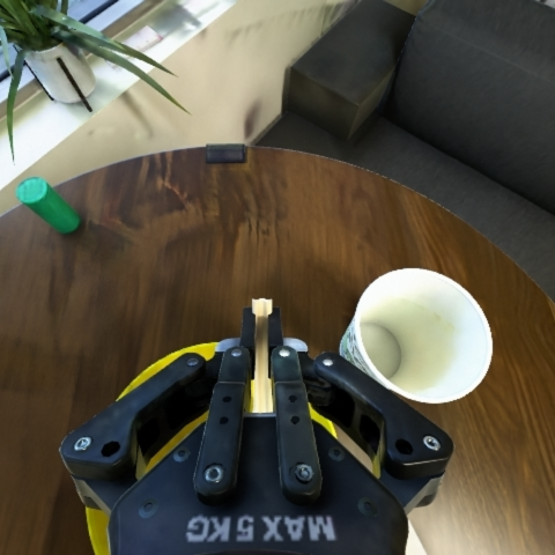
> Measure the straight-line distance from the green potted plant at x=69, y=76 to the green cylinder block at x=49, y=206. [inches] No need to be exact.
roughly 17 inches
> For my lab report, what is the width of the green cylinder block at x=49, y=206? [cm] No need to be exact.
Looks like 3 centimetres.
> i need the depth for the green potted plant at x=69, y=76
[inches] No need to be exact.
Looks like 24 inches.
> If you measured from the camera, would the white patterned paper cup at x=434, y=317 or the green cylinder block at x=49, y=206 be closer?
That's the white patterned paper cup.
